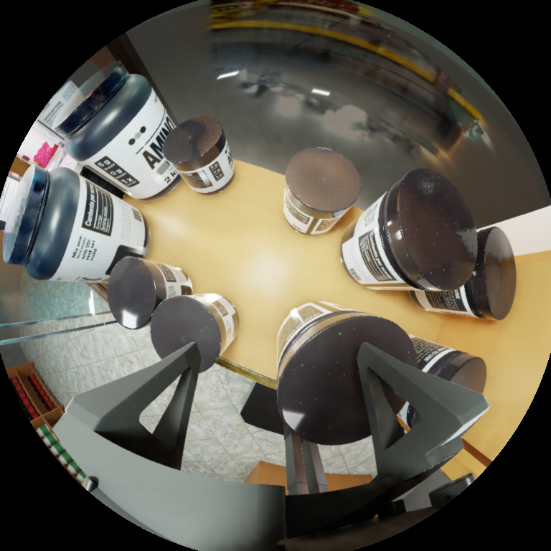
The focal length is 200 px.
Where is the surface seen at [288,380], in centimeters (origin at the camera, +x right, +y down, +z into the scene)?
(1.0, 7.5, 12.8)

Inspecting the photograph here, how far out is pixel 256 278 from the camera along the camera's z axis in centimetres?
31.2

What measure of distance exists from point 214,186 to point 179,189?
0.092 m

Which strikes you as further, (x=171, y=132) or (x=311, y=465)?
(x=311, y=465)

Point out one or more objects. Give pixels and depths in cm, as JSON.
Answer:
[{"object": "large black tub", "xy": [360, 255], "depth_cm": 22.4}]

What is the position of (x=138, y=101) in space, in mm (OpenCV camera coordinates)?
(-168, -213, 130)

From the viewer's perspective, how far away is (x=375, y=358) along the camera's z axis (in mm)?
84

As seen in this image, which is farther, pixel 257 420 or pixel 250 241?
pixel 257 420

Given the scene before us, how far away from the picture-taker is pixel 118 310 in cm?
19.6

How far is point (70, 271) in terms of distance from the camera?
0.155 metres

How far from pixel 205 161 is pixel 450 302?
15.40 inches

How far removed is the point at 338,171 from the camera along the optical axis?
20.4 centimetres

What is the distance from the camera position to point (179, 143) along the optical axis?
0.208m

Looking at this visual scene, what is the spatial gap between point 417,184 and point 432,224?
4.0cm

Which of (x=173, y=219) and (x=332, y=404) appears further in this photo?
(x=173, y=219)

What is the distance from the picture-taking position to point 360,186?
203 mm

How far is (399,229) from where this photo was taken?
136 millimetres

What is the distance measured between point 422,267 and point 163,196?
0.409m
